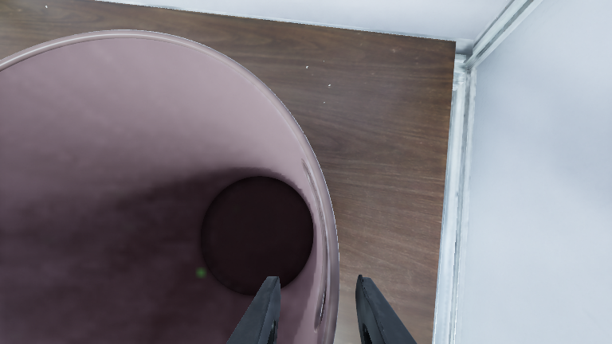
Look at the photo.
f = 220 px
> Shift needed to aim at point (26, 137), excluding any forward motion? Give it in centimetres. No need to be exact.
It needs 19 centimeters to the left and 4 centimeters up.
> Point (349, 172): still ahead of the fingertips after they advance 20 centimeters in the direction they face?
yes
> Point (485, 214), left or right of the fingertips, and how much? Give it in centimetres. No need to be exact.
Looks like 28 centimeters to the right.
> What forward distance along the gripper's axis separates the fingertips from point (485, 214)? Give it in centimetres. No need to be exact.
Still 23 centimeters.
